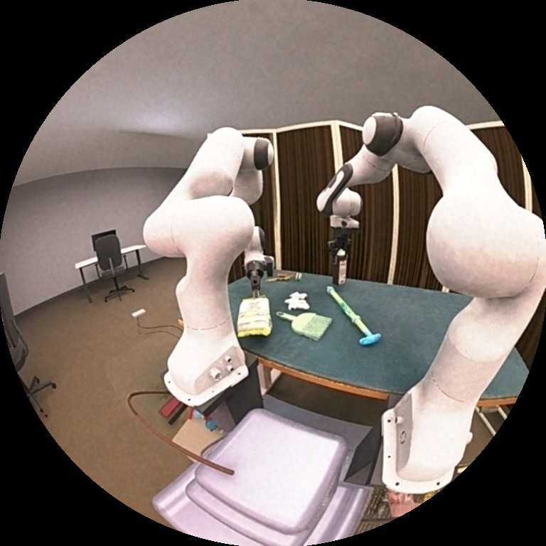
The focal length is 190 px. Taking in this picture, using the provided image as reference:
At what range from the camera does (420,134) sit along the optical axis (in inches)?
7.24

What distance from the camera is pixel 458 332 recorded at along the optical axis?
5.85 inches

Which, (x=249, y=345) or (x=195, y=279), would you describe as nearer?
(x=195, y=279)

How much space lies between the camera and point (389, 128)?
9.31 inches

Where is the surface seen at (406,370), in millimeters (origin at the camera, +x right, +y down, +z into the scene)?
(346, 252, 361)

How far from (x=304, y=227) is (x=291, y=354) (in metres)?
0.976

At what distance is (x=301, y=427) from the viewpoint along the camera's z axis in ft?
0.839

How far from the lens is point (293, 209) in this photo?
1.278m

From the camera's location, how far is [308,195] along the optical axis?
1200mm

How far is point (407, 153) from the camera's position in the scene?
0.863 ft

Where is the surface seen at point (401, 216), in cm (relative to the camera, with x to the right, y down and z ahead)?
(99.1, -43.7, 118.6)

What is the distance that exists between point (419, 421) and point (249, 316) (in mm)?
509

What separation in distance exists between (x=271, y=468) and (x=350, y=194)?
0.809 meters

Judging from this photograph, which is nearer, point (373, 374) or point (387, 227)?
point (373, 374)

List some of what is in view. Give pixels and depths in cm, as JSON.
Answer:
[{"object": "green hand brush", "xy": [312, 321], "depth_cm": 61.5}]

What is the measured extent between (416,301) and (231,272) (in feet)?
4.016

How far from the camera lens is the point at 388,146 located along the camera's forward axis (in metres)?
0.265
